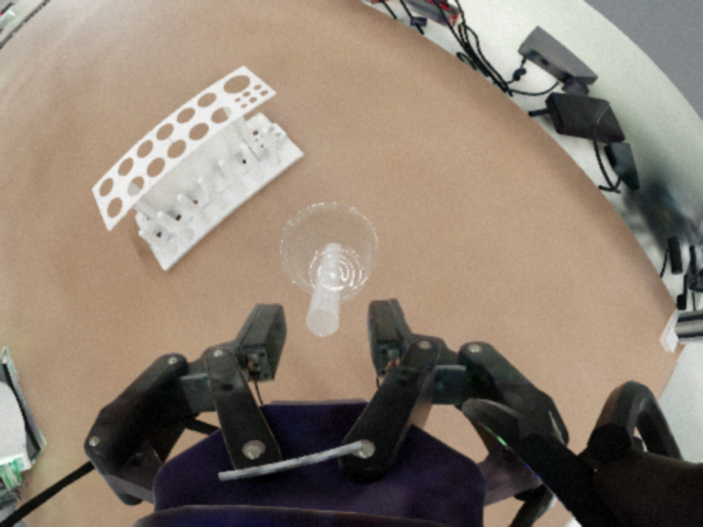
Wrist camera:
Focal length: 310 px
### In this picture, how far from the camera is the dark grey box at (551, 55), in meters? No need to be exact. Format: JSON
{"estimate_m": 0.41}

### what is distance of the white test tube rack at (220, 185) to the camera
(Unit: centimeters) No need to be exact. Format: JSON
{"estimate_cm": 36}

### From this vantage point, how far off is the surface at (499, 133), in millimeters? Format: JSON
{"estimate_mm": 386}

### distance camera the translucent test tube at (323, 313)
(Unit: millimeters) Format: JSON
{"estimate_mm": 198}

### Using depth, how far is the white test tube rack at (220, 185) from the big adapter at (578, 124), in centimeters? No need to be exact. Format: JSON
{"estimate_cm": 53}

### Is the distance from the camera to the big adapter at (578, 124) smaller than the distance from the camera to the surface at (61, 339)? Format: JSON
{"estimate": false}

